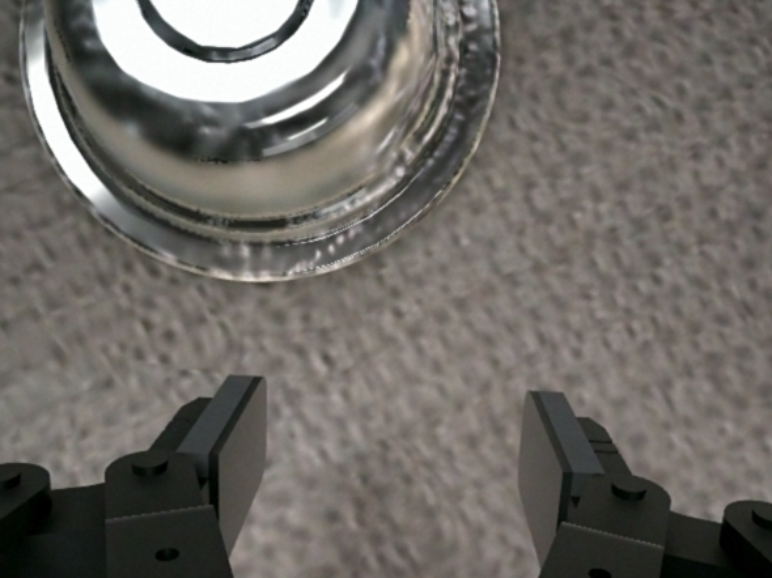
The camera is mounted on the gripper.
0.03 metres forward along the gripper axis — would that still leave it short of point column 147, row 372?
Yes.

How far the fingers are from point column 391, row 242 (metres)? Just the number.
0.075

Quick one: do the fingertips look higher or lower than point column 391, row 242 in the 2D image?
Lower.

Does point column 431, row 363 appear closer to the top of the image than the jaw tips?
Yes.

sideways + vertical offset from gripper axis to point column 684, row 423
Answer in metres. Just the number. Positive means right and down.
(+0.079, +0.024)

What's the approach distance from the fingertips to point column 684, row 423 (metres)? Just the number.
0.059

